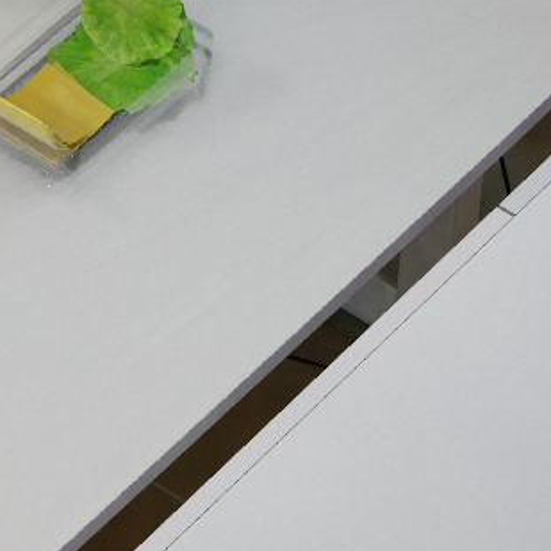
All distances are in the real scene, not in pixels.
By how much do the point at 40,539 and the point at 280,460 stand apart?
52.6cm

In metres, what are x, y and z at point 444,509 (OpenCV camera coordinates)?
(0.116, 0.160, 2.964)

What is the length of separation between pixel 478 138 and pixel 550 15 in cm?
17.4

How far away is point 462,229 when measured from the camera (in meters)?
4.554

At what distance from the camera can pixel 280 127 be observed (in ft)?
12.447

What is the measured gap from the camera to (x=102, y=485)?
11.511ft

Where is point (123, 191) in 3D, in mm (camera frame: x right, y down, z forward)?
(-131, -72, 3731)

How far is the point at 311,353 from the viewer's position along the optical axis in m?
4.723

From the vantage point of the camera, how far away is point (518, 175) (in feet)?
16.152

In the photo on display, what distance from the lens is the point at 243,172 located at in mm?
3755

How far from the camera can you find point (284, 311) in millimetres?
3648

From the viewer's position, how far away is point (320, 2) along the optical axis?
153.68 inches
